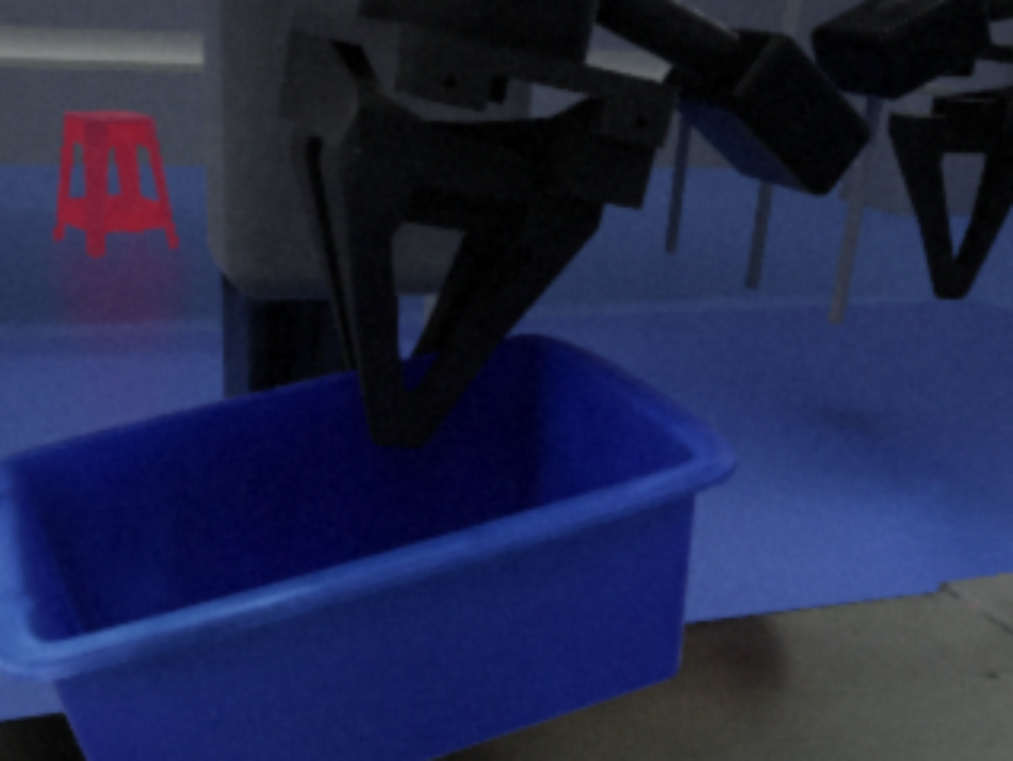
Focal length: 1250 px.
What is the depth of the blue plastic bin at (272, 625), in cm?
24.7
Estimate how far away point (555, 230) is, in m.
0.30
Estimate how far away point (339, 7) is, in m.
0.62
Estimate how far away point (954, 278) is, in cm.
52.4
